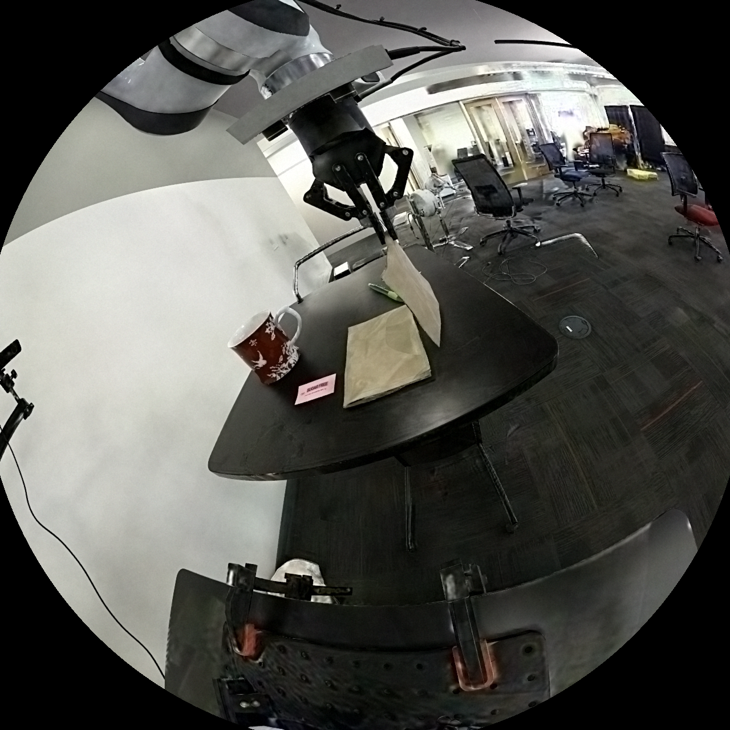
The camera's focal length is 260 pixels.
### Looking at this photo, what's the depth of the maroon mug located at 268,352? Answer in a sentence.
The maroon mug located at 268,352 sits 39.4 cm from the camera.

### Which sits further from the lens, the pink sugar-free packet located at 329,381 or the brown paper located at 396,280? Answer in a sentence.
Ranking the brown paper located at 396,280 and the pink sugar-free packet located at 329,381 by depth, the farther comes out as the pink sugar-free packet.

### Guess how far the spot at 510,568 is from the lens. Answer in a sentence.
Measured from the camera, the spot at 510,568 is 69.1 cm away.

